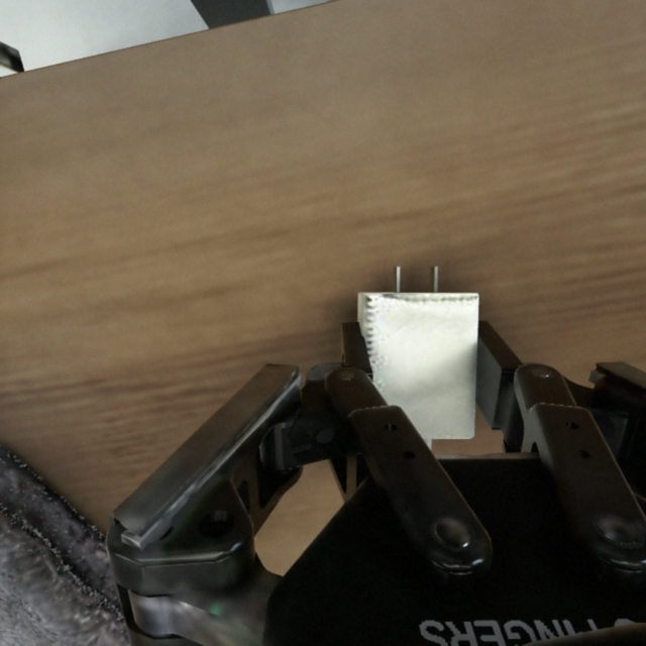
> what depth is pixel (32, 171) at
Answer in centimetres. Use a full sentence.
In camera coordinates, pixel (32, 171) has a depth of 16.6 centimetres.
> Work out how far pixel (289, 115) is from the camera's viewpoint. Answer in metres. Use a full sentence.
Along the camera's viewing axis, pixel (289, 115) is 0.162 metres out.
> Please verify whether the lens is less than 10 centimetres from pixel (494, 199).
Nope
